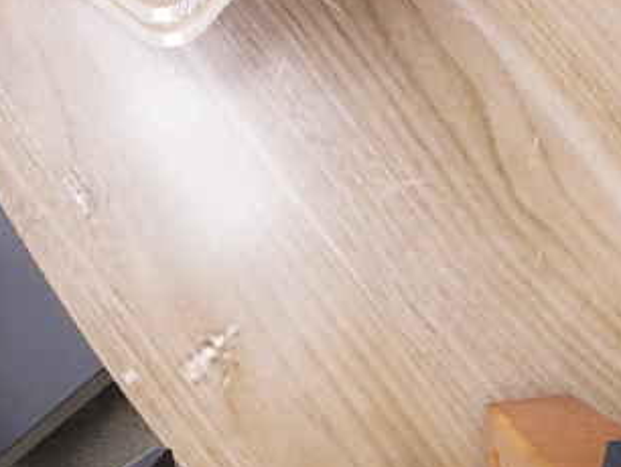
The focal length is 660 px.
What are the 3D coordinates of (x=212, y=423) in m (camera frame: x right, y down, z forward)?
(-0.042, 0.079, 0.268)

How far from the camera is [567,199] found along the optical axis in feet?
0.85

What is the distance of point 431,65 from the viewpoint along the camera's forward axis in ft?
0.88

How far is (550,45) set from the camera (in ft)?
0.86

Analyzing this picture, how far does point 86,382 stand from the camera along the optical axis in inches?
35.71

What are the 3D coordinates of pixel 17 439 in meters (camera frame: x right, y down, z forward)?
(-0.447, 0.315, 0.912)

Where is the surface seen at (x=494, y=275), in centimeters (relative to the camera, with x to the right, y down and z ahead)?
(7.4, 1.7, 26.2)

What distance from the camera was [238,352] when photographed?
268mm

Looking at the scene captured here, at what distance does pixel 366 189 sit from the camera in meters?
0.27

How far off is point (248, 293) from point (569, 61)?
0.17 meters

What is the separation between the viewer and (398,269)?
0.27 metres

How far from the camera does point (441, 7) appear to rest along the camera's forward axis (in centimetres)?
26.8

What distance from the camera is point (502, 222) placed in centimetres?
26.2

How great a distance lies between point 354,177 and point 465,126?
0.05m
